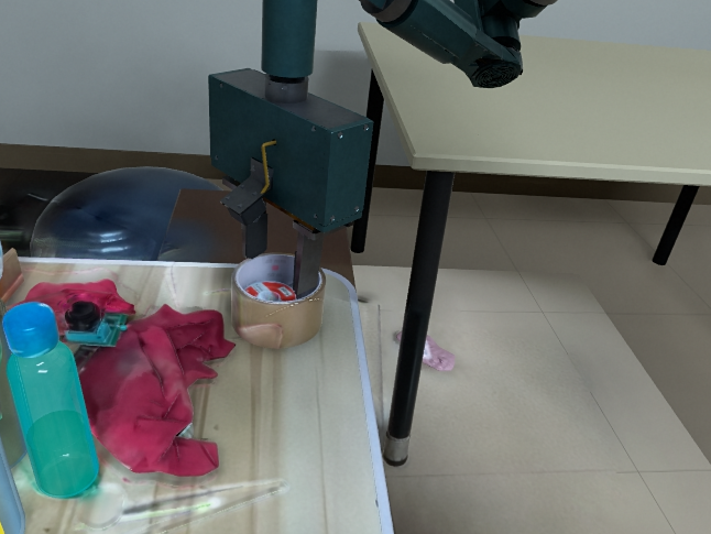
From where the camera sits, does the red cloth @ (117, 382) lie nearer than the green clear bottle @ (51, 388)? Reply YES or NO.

NO.

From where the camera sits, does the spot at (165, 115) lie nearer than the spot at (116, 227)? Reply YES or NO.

NO.

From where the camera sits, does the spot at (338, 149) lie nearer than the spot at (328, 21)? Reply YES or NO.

YES.

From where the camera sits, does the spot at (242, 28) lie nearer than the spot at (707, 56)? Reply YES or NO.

NO.

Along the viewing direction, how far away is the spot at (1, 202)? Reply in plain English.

2.17 m from the camera.

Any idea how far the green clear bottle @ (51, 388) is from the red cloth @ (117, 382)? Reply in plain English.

Approximately 0.12 m.

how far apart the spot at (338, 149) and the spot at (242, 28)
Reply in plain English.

Roughly 1.94 m.

